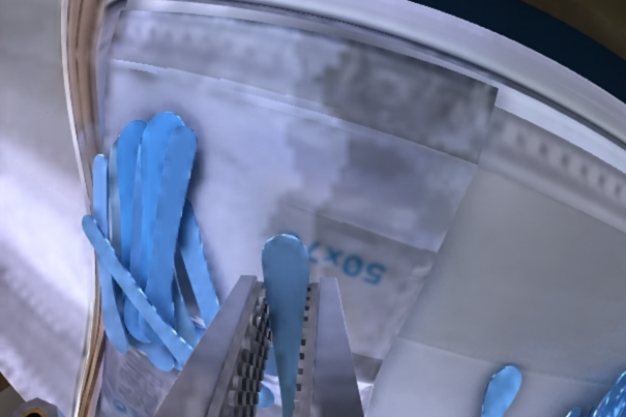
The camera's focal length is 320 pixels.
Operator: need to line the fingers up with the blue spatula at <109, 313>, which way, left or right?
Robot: left
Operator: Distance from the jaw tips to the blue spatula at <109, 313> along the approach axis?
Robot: 0.048 m
